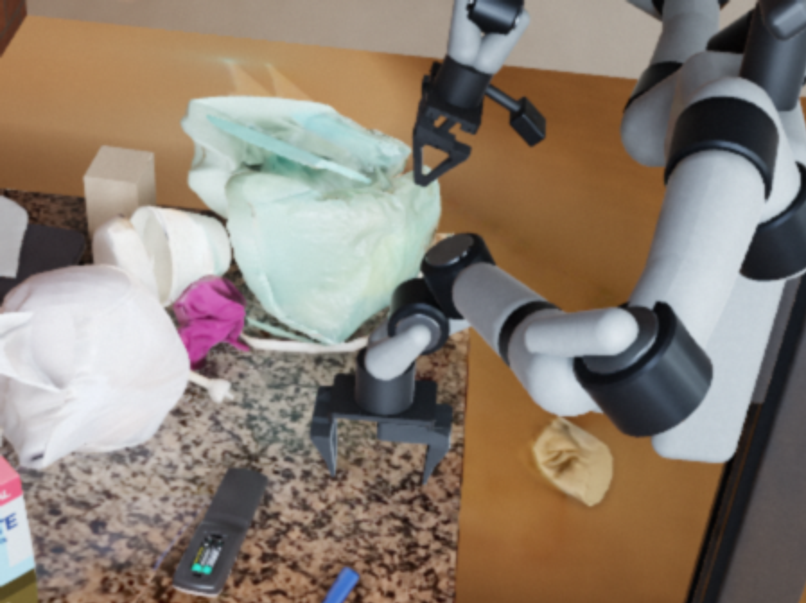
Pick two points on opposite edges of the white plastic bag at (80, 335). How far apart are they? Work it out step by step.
Actual span ≈ 20.9 cm
Edges: (64, 267), (109, 452)
Span in pixels = √((109 - 64)² + (452 - 267)²) = 190 px
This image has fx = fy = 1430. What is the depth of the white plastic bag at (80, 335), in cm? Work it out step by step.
Depth = focal length × actual span / span in pixels = 1430 × 20.9 / 190 = 157.3 cm
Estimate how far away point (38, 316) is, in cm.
151.2
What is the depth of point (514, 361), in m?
1.131
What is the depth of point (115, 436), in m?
1.578
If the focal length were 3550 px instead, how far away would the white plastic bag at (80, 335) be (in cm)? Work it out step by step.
Depth = focal length × actual span / span in pixels = 3550 × 20.9 / 190 = 390.5 cm
